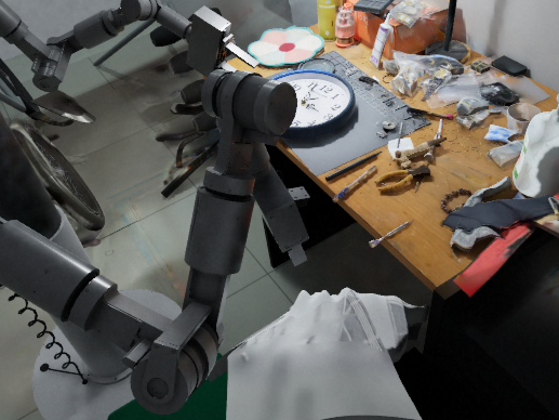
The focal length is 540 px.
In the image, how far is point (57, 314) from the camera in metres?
0.62

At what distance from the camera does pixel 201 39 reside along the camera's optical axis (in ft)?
4.33

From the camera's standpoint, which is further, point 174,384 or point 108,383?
point 108,383

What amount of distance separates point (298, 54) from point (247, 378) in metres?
0.96

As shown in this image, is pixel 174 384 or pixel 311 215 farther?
pixel 311 215

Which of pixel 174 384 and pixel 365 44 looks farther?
pixel 365 44

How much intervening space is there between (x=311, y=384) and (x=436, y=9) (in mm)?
1043

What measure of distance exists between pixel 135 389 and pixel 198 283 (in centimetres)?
15.0

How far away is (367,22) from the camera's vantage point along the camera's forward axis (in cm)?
146.1

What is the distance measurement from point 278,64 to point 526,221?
796mm

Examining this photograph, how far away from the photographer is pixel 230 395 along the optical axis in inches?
32.53

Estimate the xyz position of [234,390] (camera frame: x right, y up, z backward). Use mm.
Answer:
(-71, -279, -831)

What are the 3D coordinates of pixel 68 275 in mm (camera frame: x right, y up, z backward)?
(-244, -76, -615)

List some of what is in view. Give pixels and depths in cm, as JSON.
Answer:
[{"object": "white glue tube", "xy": [377, 47], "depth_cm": 139.8}, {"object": "dark navy cloth", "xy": [503, 214], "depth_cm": 98.5}, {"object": "grey mat", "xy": [356, 143], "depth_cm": 122.6}, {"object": "white lotion bottle", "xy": [556, 131], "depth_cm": 96.3}]

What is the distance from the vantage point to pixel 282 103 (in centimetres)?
59.1

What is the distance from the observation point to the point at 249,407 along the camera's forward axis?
80.5 cm

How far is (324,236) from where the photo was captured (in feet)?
7.39

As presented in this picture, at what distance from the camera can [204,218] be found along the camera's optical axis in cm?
62.5
